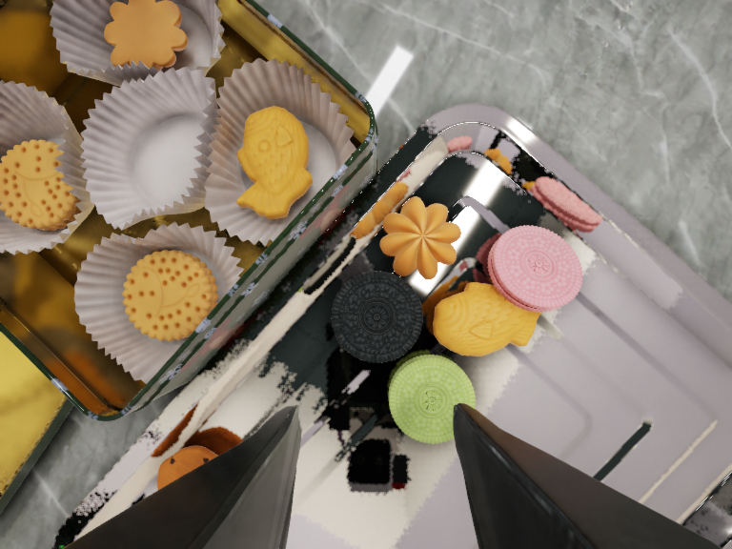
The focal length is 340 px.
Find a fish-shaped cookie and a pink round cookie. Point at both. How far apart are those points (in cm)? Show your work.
Fish-shaped cookie: pixel (479, 316), depth ~ 16.3 cm
Pink round cookie: pixel (528, 260), depth ~ 16.5 cm
Difference in the image plane ~ 3.7 cm
Depth difference = 16.5 - 16.3 = 0.2 cm
Total distance = sqrt(difference in the image plane**2 + depth difference**2) = sqrt(3.7**2 + 0.2**2) = 3.7 cm
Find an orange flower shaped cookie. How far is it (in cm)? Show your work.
Pixel: (421, 230)
Edge pixels: (401, 211), (438, 264)
Apparent size = sqrt((438 - 401)**2 + (264 - 211)**2) = 65 px
True size ~ 3.4 cm
Distance from the camera = focal length * true size / apparent size = 340 * 3.4 / 65 = 17.8 cm
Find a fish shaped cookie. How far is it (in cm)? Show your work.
Pixel: (282, 172)
Edge pixels: (274, 106), (274, 218)
Apparent size = 218 - 106 = 112 px
True size ~ 5.7 cm
Distance from the camera = focal length * true size / apparent size = 340 * 5.7 / 112 = 17.3 cm
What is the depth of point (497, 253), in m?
0.165
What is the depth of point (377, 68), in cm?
18.8
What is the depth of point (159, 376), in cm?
13.5
